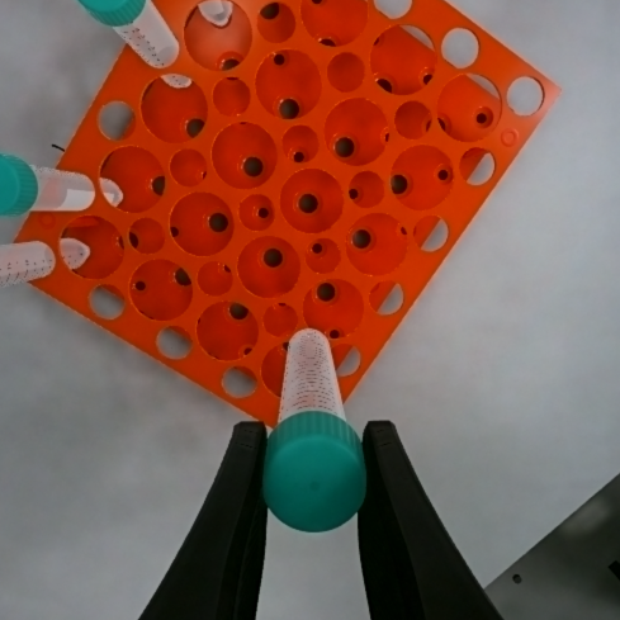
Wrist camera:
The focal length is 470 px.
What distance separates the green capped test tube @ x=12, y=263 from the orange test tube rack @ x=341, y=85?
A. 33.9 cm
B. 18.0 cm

B.

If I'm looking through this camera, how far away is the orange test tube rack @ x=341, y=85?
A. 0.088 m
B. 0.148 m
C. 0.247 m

C.

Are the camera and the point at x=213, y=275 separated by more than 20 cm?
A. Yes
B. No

A.

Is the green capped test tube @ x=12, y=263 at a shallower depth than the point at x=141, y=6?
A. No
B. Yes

A.

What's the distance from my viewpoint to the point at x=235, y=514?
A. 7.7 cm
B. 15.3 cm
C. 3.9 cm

A.

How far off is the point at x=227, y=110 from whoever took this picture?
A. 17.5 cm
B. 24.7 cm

B.

